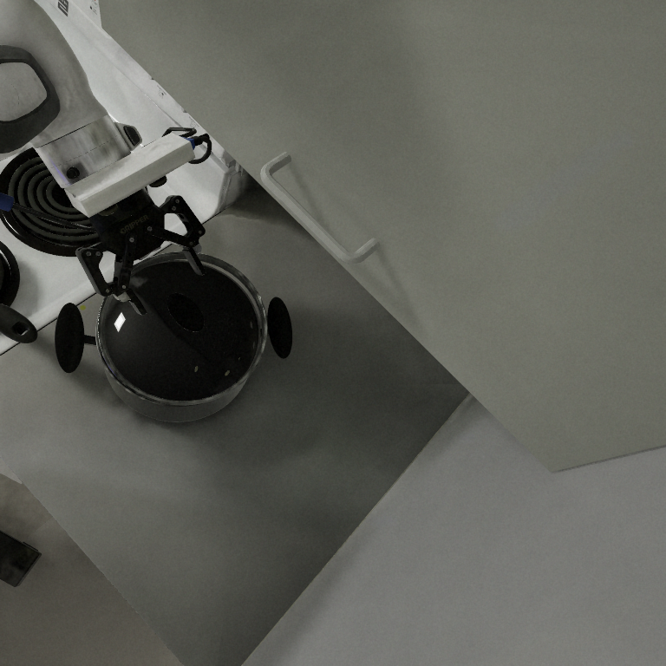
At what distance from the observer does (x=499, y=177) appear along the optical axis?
0.969 feet

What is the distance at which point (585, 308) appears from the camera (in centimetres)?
31.0

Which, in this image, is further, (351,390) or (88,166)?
(351,390)

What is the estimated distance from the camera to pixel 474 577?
1.296ft

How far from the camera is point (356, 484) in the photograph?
85.2 centimetres

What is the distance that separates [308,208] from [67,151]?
0.296 m

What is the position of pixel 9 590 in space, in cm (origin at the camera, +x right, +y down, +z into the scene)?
(-86.3, 68.5, 142.3)

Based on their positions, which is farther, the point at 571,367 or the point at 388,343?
the point at 388,343

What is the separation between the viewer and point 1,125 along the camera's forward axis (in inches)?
18.60

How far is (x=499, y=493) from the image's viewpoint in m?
0.486

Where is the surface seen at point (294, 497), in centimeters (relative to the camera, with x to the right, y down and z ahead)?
(-5.9, 25.2, 81.8)

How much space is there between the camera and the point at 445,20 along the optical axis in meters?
0.261

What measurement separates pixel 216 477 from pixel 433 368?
0.425 meters

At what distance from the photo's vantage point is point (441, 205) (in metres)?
0.336

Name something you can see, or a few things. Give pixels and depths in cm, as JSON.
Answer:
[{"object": "saucepan", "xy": [16, 326], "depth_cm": 69.8}, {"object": "black pot", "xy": [67, 328], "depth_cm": 71.5}]

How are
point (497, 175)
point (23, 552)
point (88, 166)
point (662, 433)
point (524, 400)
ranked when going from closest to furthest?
point (497, 175), point (662, 433), point (524, 400), point (88, 166), point (23, 552)

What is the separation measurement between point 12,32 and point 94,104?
91 millimetres

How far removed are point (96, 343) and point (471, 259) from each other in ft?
1.820
